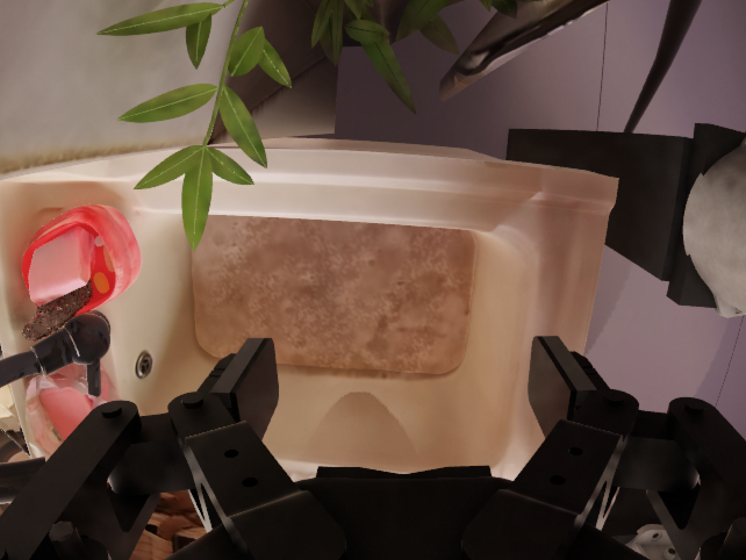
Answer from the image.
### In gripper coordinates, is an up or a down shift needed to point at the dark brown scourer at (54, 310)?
Down.

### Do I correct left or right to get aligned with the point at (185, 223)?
Left.

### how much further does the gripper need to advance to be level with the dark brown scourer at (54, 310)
22.8 centimeters.

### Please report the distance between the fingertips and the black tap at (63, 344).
39.3 centimeters.

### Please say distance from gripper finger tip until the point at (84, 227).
41.5 centimeters.

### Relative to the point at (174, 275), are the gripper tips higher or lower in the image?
Lower.

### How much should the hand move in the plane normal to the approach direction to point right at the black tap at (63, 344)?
Left by 30.8 centimeters / down by 9.7 centimeters.

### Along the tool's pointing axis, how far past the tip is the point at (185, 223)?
10.1 centimeters.

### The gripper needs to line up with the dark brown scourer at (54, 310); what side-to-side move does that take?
Left by 31.4 centimeters.

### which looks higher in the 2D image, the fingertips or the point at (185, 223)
The point at (185, 223).

